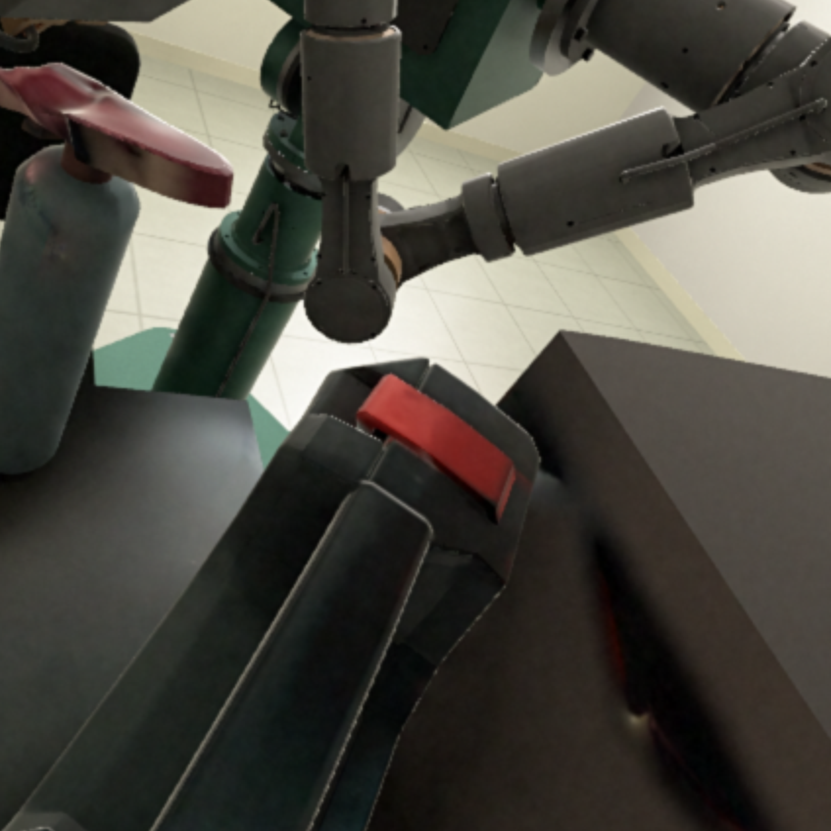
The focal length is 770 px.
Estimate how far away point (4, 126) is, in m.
1.017
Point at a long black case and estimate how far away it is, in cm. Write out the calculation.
Location: (392, 561)
Opposite edges: (172, 607), (387, 770)
Apparent size = sqrt((387 - 172)^2 + (770 - 607)^2) = 270 px
Actual size ≈ 7.9 cm
Depth = focal length * actual size / apparent size = 770 * 7.9 / 270 = 22.5 cm
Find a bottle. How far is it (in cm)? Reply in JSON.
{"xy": [42, 314], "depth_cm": 39.9}
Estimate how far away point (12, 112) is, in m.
1.007
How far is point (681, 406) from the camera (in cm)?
32.7
